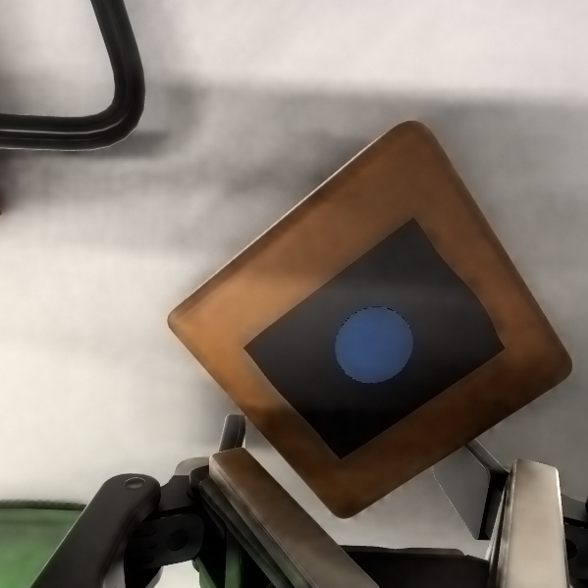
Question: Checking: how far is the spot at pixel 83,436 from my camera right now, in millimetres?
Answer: It's 174 millimetres away.

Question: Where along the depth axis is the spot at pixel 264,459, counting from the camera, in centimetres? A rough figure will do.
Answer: About 18 centimetres from the camera.

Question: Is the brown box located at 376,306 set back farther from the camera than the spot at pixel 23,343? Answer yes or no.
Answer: No

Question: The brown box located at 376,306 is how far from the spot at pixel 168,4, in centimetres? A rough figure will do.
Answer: Straight line: 11 centimetres.

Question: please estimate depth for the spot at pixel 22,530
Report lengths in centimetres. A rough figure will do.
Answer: Looks like 16 centimetres.

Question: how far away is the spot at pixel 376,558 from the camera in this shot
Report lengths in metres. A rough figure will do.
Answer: Close to 0.09 metres.

